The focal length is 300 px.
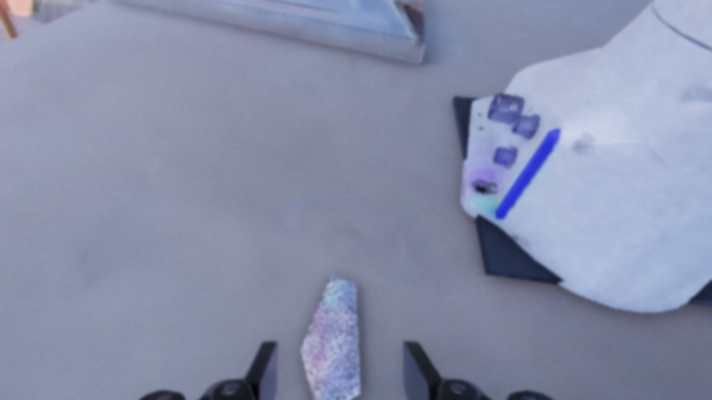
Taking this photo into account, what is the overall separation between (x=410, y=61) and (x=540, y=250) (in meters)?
0.276

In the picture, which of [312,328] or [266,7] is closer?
[312,328]

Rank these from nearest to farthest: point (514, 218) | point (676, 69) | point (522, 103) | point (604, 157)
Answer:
point (676, 69), point (604, 157), point (514, 218), point (522, 103)

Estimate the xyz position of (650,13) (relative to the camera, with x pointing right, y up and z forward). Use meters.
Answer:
(0.138, 0.091, 0.152)

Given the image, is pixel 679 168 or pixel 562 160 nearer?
pixel 679 168

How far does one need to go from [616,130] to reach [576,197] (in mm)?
42

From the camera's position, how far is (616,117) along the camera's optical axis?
0.163m

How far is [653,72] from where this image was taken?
0.147m

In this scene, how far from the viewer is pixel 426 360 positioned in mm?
123

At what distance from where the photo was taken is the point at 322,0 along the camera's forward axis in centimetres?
41.6

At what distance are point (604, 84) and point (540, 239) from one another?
0.099m

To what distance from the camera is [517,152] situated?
233mm

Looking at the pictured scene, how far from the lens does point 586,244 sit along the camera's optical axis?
0.197 m

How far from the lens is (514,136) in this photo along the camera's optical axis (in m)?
0.246

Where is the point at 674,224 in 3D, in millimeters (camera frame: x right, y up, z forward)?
(155, -10, 167)

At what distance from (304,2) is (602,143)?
409 mm

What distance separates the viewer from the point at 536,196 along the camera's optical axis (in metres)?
0.204
